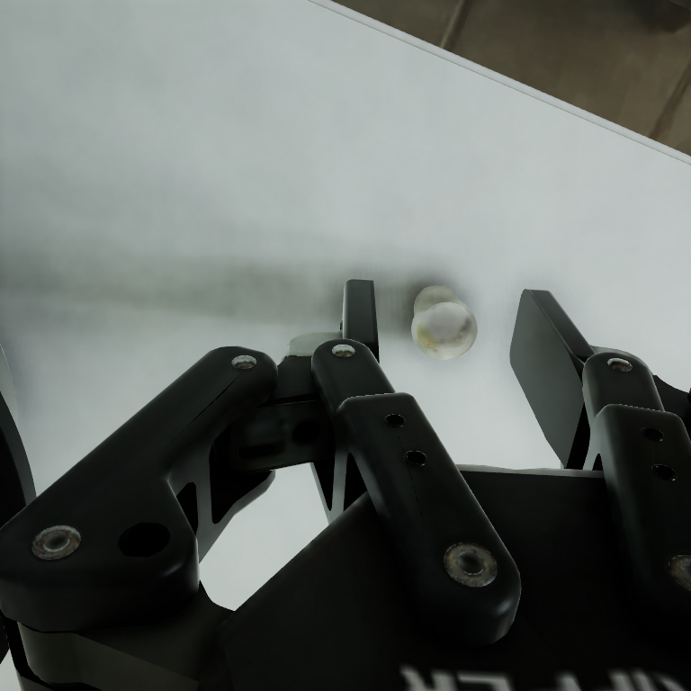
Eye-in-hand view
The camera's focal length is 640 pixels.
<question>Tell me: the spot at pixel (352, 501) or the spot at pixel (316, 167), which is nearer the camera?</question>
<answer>the spot at pixel (352, 501)</answer>
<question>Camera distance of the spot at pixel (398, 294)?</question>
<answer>17.5 centimetres</answer>
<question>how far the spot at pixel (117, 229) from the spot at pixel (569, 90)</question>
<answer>84.0 centimetres</answer>
